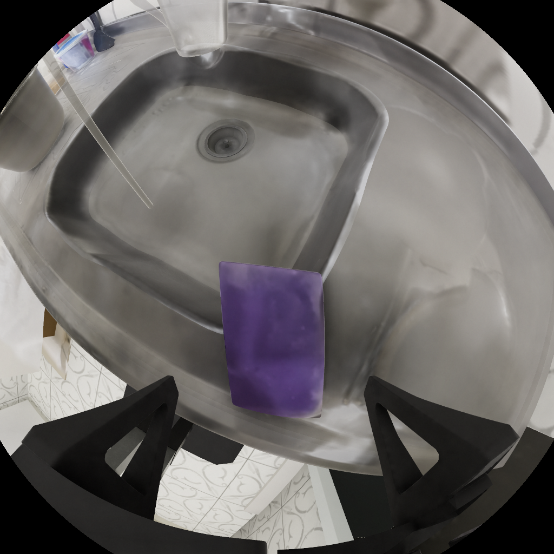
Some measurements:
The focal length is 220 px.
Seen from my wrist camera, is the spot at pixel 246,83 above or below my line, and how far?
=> Up by 31.3 centimetres
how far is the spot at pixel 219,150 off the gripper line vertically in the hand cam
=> Up by 19.3 centimetres
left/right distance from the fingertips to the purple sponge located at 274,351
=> Right by 0.2 centimetres
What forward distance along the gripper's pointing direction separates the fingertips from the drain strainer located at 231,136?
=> Around 30.1 centimetres
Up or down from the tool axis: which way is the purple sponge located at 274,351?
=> Down
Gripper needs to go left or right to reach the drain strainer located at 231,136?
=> Left
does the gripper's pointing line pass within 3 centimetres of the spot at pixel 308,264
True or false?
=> False
